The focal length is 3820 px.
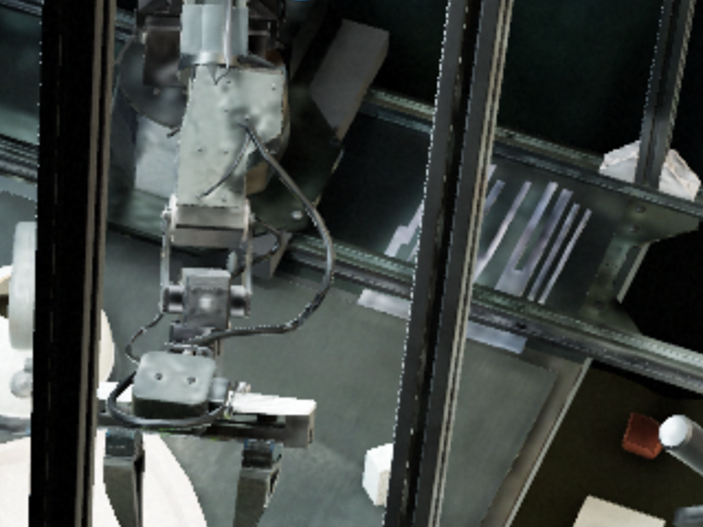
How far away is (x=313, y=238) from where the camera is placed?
111.90 inches

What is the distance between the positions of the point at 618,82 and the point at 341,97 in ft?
0.69

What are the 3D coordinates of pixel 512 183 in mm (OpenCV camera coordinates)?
(123, -61, 2928)

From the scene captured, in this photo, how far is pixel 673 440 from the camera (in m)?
2.36

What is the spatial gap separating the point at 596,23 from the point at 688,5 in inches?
4.77

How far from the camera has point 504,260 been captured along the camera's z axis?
2869mm

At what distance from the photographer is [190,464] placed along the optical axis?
8.861 feet

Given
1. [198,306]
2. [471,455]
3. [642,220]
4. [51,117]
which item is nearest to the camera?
[51,117]

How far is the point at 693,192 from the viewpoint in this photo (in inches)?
114.31

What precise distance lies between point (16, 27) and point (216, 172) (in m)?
0.65

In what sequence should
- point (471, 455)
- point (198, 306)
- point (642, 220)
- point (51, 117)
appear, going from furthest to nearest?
point (642, 220)
point (471, 455)
point (198, 306)
point (51, 117)

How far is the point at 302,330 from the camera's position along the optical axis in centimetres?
280.1

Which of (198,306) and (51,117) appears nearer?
(51,117)

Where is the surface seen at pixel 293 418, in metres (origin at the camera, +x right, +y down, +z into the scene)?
(-0.037, 0.097, 2.399)

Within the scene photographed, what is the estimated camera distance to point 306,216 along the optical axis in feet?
9.27

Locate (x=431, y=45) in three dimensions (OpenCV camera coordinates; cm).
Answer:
(6.3, -17.1, 300.0)

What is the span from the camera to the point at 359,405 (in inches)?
108.39

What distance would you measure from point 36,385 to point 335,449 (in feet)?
4.31

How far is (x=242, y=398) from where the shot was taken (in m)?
2.42

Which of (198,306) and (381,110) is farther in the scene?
(381,110)

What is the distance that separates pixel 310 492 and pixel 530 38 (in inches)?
17.42

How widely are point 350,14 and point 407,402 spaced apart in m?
1.50

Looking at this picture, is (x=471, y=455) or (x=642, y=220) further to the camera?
(x=642, y=220)
